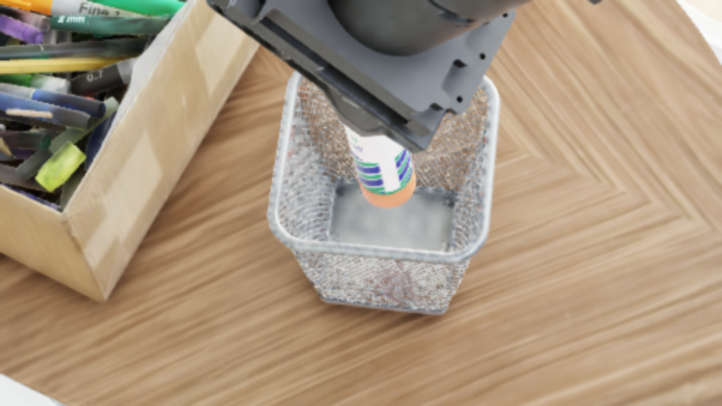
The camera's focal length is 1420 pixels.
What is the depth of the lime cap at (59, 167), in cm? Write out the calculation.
Actual span ~ 2.6 cm
Endpoints: (42, 185), (78, 149)
Span in the image = sqrt((78 - 42)**2 + (185 - 149)**2) = 51 px
Depth = focal length * actual span / span in the image = 1420 * 2.6 / 51 = 72.4 cm
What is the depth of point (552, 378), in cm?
72.2
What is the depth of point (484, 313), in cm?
73.8
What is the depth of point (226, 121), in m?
0.790
